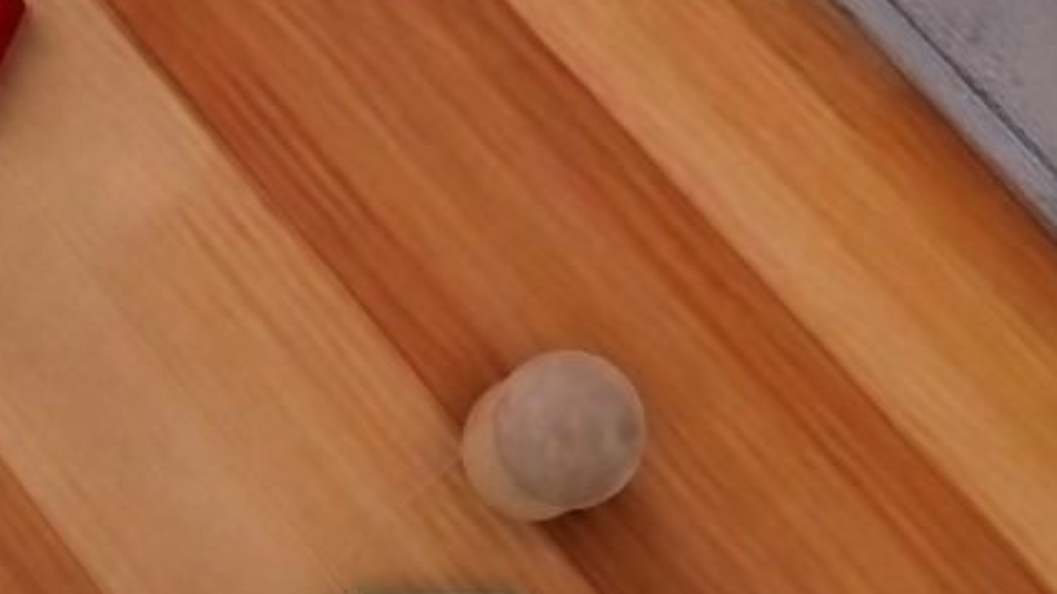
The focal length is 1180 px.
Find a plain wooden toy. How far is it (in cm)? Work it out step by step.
Position in the image: (544, 417)
Endpoints: (511, 373), (597, 503)
Size in the image = √((597 - 511)² + (503 - 373)²) = 156 px
Physical size ≈ 2.0 cm
Distance from the camera = focal length × physical size / size in the image = 1180 × 2.0 / 156 = 15.1 cm
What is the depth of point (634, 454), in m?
0.150
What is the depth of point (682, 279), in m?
0.214
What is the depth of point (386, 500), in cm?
20.0
